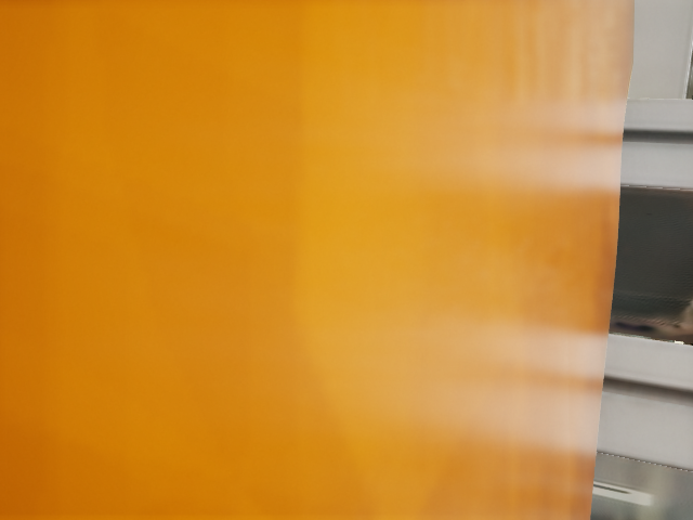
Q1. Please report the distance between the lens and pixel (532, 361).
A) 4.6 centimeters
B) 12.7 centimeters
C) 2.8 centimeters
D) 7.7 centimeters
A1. B)

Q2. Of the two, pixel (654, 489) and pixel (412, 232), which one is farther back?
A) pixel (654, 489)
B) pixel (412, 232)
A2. A)

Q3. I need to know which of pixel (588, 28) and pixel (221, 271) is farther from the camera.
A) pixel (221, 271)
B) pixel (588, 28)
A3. B)

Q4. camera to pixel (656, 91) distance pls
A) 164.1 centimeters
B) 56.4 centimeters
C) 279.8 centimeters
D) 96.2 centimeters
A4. B)

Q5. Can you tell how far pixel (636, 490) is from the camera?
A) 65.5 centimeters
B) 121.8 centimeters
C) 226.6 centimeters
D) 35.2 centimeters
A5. D)

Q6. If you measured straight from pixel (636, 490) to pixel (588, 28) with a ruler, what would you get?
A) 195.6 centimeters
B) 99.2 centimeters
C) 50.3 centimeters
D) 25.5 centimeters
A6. D)

